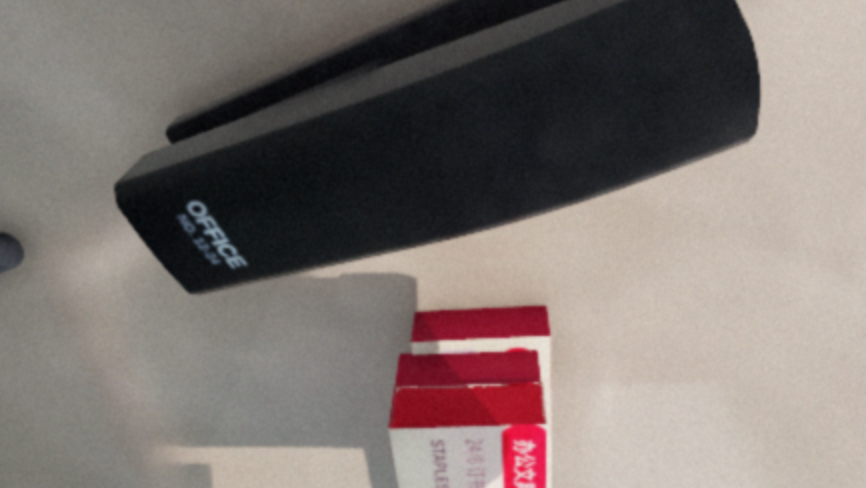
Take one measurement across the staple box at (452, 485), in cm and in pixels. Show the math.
Real size ≈ 3.8 cm
Edges: (398, 487), (545, 483)
Size in the image = √((545 − 398)² + (487 − 483)²) = 147 px
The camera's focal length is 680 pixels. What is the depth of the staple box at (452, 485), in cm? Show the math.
Depth = focal length × real size / size in the image = 680 × 3.8 / 147 = 17.6 cm
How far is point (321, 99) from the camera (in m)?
0.124
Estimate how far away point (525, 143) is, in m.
0.107
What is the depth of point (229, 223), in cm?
13.0
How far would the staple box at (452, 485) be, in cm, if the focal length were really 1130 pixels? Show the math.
Depth = focal length × real size / size in the image = 1130 × 3.8 / 147 = 29.2 cm
